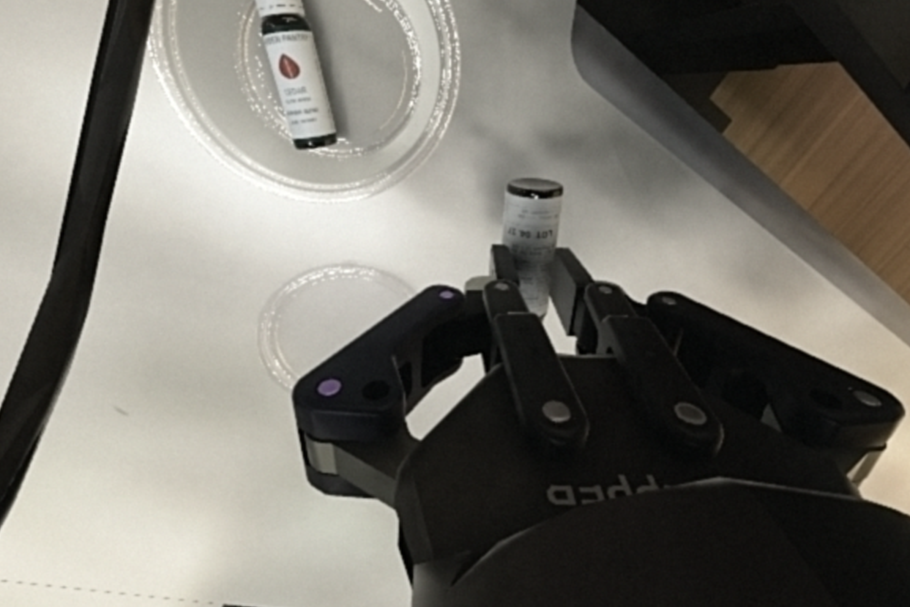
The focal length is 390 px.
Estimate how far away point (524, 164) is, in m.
0.264
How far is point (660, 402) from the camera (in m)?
0.077
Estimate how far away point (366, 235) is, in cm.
26.3
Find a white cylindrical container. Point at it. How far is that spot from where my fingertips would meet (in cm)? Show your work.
Where the fingertips would meet: at (530, 267), depth ≈ 17.3 cm
White cylindrical container: at (309, 117), depth ≈ 20.5 cm
Forward = object depth - fingertip depth = 20.5 - 17.3 = 3.2 cm
Right of the fingertips ≈ -10.9 cm
Down from the fingertips ≈ -7.7 cm
Straight-line distance = sqrt(forward^2 + right^2 + down^2) = sqrt(3.2^2 + (-10.9)^2 + (-7.7)^2) = 13.7 cm
